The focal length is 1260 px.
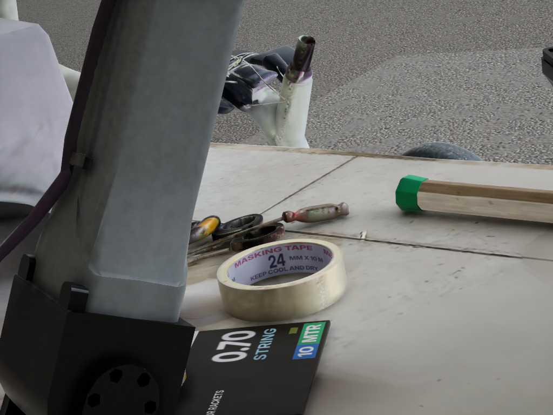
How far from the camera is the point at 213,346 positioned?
2.752 ft

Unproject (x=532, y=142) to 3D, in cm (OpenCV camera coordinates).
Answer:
(44.5, -11.2, 218.6)

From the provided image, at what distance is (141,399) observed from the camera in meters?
0.542

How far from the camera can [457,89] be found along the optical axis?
262.7 centimetres

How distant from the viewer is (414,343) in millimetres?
802

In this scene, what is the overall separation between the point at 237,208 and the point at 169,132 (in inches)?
22.45

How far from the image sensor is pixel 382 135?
7.998ft

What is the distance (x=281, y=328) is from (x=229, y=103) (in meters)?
0.718

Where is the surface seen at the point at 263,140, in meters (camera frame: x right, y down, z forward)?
(-0.026, -0.138, 2.595)

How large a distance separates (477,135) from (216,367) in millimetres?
1563

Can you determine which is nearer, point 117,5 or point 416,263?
point 117,5

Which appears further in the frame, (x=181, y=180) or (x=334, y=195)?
(x=334, y=195)

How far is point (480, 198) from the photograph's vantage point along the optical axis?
38.45 inches

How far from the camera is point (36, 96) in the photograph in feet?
3.246

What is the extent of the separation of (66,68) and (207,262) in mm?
880

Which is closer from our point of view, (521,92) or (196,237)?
(196,237)

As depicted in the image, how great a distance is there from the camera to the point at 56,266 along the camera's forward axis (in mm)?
551
